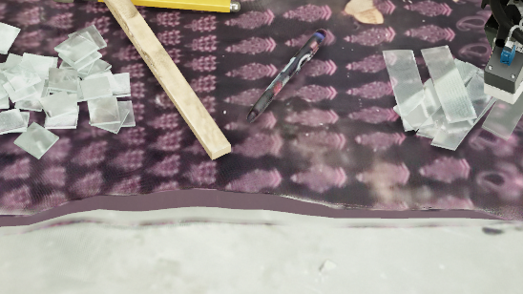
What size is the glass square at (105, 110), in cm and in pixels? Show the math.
True size ≈ 2.7 cm
Endpoints: (88, 113), (118, 109)
Size in the image = √((118 − 88)² + (113 − 109)²) = 30 px
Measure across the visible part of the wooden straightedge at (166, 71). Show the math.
True size ≈ 2.2 cm
Endpoints: (156, 79), (176, 65)
Size in the image = √((176 − 156)² + (79 − 65)²) = 24 px
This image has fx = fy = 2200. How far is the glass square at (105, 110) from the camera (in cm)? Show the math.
Depth = focal length × true size ÷ size in the image = 2200 × 2.7 ÷ 30 = 198.0 cm
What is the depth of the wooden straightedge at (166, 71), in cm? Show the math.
Depth = focal length × true size ÷ size in the image = 2200 × 2.2 ÷ 24 = 201.7 cm
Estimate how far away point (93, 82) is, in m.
1.997
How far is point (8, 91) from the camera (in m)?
1.981
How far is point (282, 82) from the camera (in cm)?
200.6
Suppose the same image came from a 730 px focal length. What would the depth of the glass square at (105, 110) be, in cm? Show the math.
Depth = focal length × true size ÷ size in the image = 730 × 2.7 ÷ 30 = 65.7 cm
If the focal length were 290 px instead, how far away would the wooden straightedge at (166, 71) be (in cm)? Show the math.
Depth = focal length × true size ÷ size in the image = 290 × 2.2 ÷ 24 = 26.6 cm
